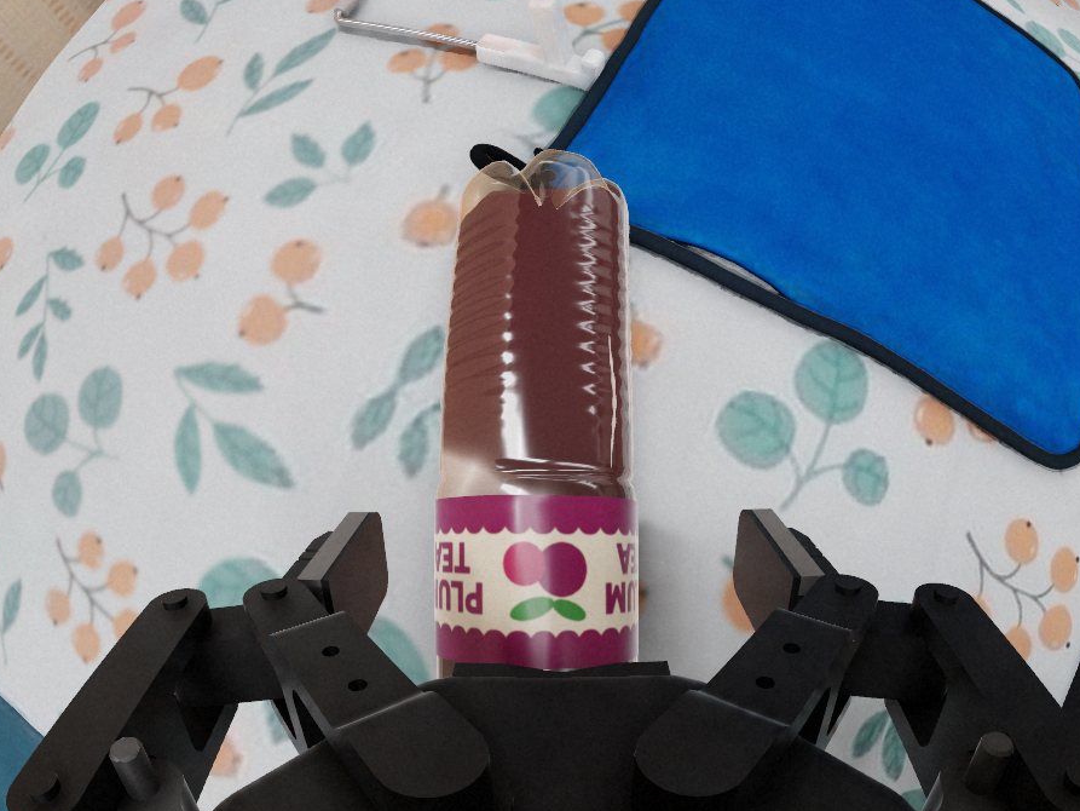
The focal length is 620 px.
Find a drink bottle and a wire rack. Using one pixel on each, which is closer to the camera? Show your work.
Drink bottle: pixel (546, 360), depth ≈ 17.1 cm
Wire rack: pixel (577, 68), depth ≈ 24.4 cm
Compare the depths: 17.1 < 24.4
Closer: drink bottle
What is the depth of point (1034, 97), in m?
0.250
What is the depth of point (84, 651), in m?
0.220
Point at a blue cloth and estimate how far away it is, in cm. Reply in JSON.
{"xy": [854, 201], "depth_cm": 24.2}
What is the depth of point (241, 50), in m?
0.268
